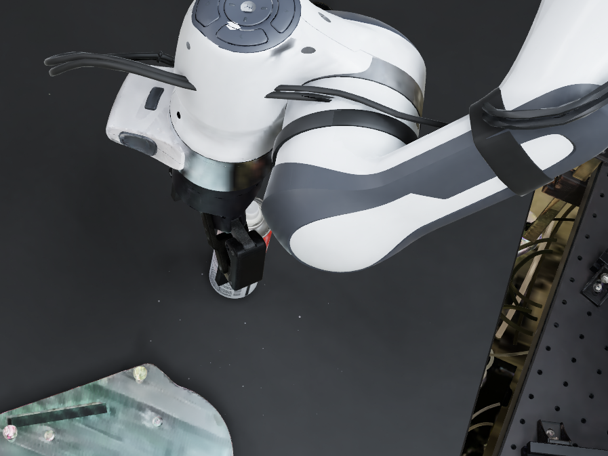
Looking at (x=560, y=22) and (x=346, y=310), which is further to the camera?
(x=346, y=310)

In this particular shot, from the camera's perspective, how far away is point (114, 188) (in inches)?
51.11

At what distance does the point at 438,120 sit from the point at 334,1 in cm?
20.3

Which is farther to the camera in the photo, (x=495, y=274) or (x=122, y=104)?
(x=495, y=274)

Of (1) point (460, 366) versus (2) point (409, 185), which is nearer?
(2) point (409, 185)

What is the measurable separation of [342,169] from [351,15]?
0.453 ft

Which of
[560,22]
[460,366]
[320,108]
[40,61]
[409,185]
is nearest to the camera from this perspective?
[560,22]

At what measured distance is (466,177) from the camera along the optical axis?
0.72 m

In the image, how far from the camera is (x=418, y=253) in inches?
51.96

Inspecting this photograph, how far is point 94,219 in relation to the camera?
1278 mm

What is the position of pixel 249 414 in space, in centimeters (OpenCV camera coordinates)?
(-5.5, 19.0, 120.7)

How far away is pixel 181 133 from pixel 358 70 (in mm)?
147

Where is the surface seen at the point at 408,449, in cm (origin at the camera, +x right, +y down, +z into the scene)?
(10.7, 22.8, 121.6)

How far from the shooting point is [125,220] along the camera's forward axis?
4.210 feet

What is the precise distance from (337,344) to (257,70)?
54.1 centimetres

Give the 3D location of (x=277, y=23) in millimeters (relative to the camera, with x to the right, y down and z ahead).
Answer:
(-17, -132, 764)

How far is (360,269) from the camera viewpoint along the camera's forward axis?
80.8 cm

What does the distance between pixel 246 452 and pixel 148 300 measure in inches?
7.55

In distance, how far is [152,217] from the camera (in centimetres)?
129.0

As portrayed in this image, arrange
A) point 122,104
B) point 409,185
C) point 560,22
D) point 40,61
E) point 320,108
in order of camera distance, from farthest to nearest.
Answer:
point 40,61
point 122,104
point 320,108
point 409,185
point 560,22

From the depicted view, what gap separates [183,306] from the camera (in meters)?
1.25

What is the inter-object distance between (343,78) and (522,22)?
75.3cm

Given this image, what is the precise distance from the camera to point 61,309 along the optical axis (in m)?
1.23
